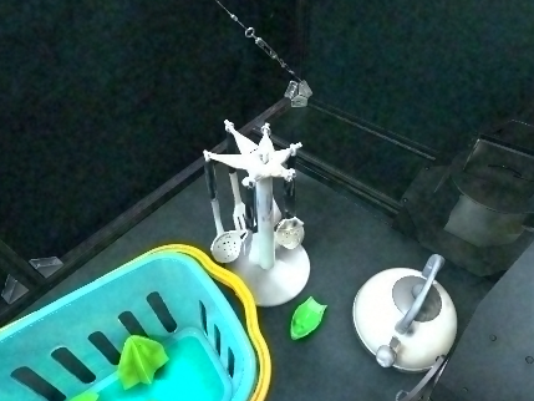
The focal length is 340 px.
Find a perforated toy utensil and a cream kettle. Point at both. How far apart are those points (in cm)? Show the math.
Perforated toy utensil: pixel (293, 232), depth ≈ 40.1 cm
Cream kettle: pixel (417, 351), depth ≈ 37.5 cm
Offset across the image ≈ 19.1 cm
Depth offset = 40.1 − 37.5 = 2.6 cm
Total distance = √(offset across the image² + depth offset²) = √(19.1² + 2.6²) = 19.3 cm
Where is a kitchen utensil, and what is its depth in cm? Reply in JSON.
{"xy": [249, 237], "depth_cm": 38.0}
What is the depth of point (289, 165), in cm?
36.3
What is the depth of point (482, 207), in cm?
43.5
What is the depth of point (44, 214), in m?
0.428
